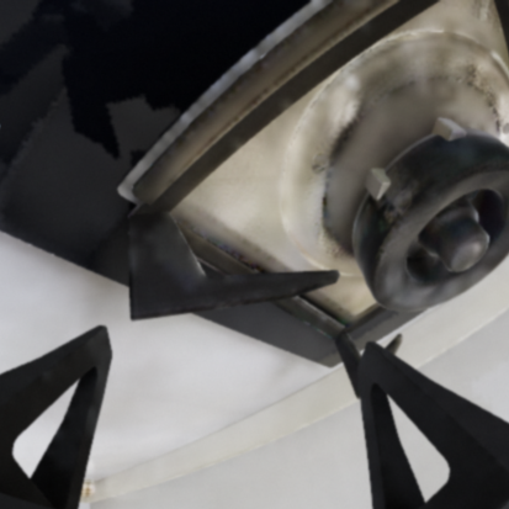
**Suppose you drive the end effector forward by 20 mm. Would you still come up short of the spot at pixel x=229, y=105? (yes/no)**
yes

**Is the gap between the fingertips and the burner cap ring located at x=467, y=248 smaller than 250 mm? (yes/no)**
yes

**Is the black pan stand located at x=170, y=247 less than 100 mm from the gripper's fingertips? (yes/no)**
yes

**In this image, how far are the gripper's fingertips from the spot at pixel x=238, y=72? Reply in plain English.**
roughly 103 mm

**Is the pointing axis of your fingers within 50 mm of the spot at pixel x=229, y=105? (yes/no)**
no

